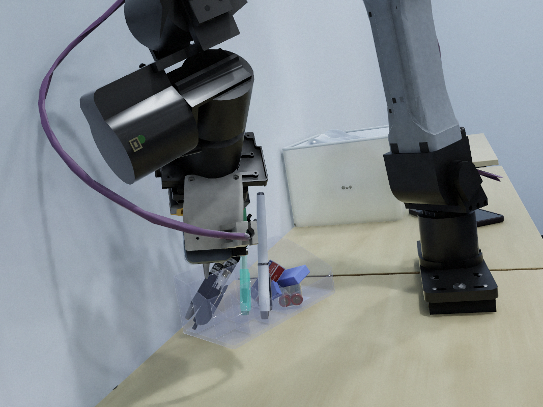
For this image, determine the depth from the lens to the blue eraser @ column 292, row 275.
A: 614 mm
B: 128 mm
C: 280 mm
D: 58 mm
A
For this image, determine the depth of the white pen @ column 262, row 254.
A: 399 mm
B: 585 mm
B
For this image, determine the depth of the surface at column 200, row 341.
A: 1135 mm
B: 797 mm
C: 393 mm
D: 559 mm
D
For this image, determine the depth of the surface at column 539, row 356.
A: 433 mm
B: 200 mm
A
